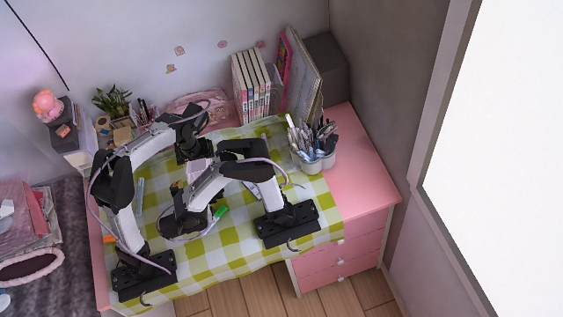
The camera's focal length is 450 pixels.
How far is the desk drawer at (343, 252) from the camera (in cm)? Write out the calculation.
True size ≈ 36.1 cm
Edge pixels: (293, 271), (382, 238)
Apparent size = sqrt((382 - 293)^2 + (271 - 238)^2) = 95 px
Depth = focal length * true size / apparent size = 450 * 36.1 / 95 = 171.0 cm
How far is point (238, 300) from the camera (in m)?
2.053
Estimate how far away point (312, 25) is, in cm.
152.6
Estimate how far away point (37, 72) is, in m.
1.326
